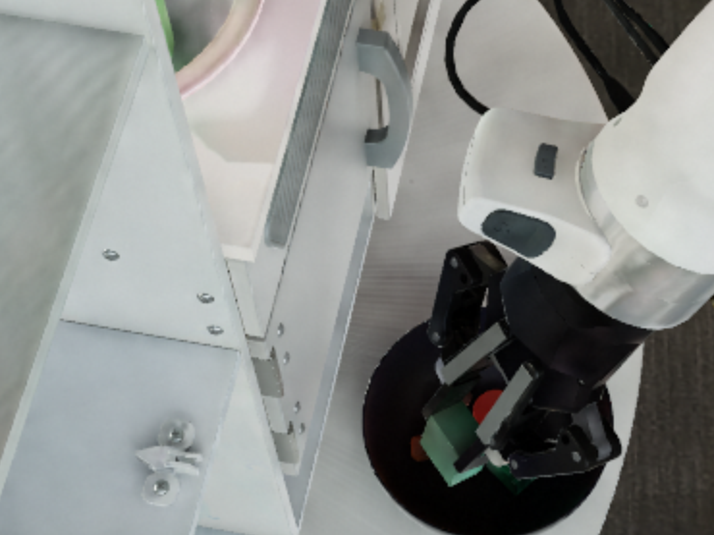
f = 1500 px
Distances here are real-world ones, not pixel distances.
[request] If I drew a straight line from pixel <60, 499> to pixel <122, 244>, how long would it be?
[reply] 5.0 inches.
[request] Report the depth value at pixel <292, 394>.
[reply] 32.2 inches.
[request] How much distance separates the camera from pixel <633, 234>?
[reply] 24.9 inches.
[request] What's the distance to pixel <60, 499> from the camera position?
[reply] 26.8 inches.
